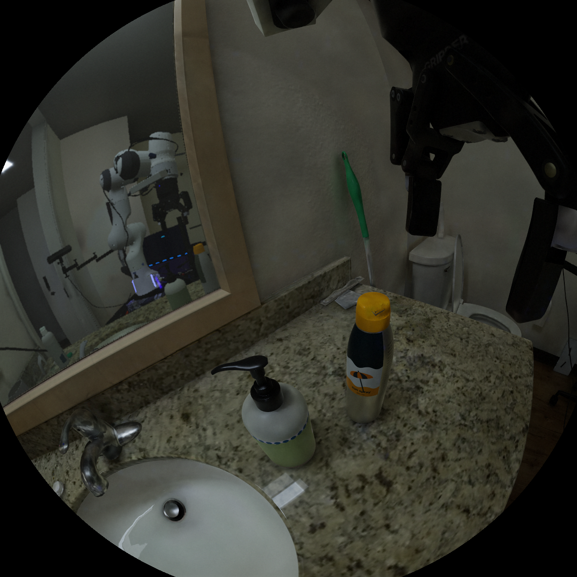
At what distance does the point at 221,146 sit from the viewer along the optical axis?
0.958 ft

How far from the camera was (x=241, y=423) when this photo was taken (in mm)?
281

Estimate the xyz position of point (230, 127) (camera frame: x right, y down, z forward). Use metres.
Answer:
(-0.107, -0.298, 0.307)

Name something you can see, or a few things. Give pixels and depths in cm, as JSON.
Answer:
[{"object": "soap pump bottle", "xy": [297, 441], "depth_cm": 17.2}, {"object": "toilet lid", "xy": [456, 292], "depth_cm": 90.5}, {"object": "faucet", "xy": [86, 418], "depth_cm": 18.3}, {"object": "spray container", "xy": [362, 369], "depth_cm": 19.6}]

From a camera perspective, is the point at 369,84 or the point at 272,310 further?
the point at 369,84

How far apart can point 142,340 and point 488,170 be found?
1.739m

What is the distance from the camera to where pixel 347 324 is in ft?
1.498

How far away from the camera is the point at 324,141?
1.481ft

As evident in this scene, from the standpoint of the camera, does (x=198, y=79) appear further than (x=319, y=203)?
No

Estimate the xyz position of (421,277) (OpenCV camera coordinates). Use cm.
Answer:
(63.0, -5.0, 87.9)

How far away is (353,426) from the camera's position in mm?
248

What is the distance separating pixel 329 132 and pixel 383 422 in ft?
2.095

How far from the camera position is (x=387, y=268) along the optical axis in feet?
2.730

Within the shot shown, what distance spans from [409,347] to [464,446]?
0.218 meters

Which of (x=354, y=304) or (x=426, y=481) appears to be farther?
(x=354, y=304)

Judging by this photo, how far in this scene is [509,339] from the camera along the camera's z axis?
0.893ft

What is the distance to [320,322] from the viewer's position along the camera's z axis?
1.587 ft

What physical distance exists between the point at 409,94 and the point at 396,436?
0.355 meters
